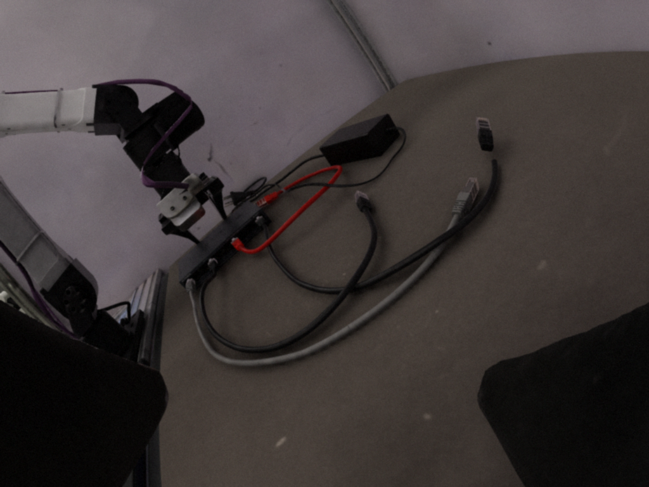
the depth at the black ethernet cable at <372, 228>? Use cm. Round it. 28
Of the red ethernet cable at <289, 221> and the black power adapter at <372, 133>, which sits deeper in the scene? black power adapter
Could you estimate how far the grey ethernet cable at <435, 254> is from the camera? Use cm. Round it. 22
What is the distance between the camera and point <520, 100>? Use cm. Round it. 32
